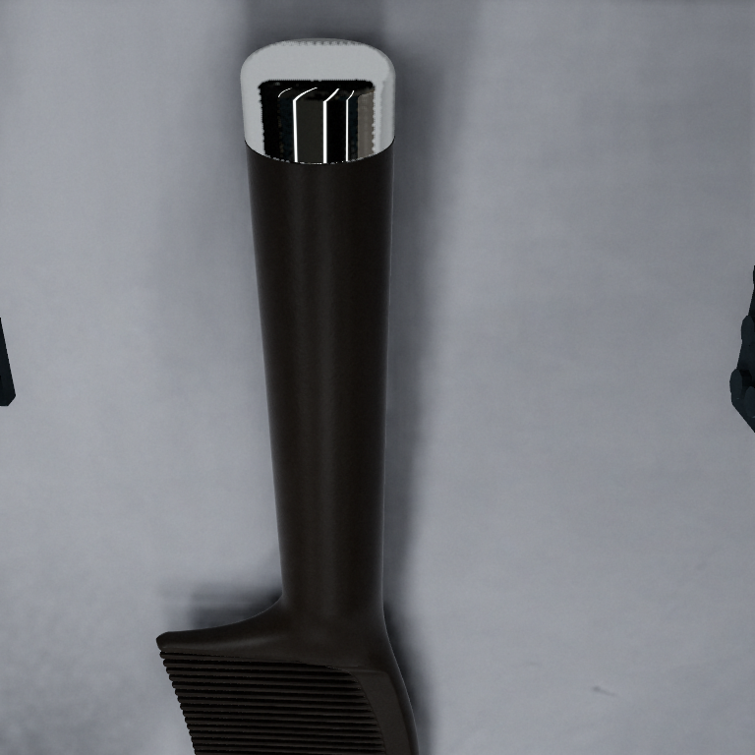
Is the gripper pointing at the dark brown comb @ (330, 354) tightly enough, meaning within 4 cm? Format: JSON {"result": true}
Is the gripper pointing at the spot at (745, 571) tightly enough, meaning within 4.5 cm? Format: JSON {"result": false}
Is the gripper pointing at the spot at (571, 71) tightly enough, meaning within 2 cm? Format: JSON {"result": false}
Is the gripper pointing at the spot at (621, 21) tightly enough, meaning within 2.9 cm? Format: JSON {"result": false}
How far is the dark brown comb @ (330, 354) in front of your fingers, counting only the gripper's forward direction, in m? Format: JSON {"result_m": 0.009}
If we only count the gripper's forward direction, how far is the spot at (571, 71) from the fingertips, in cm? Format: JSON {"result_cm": 2.6}
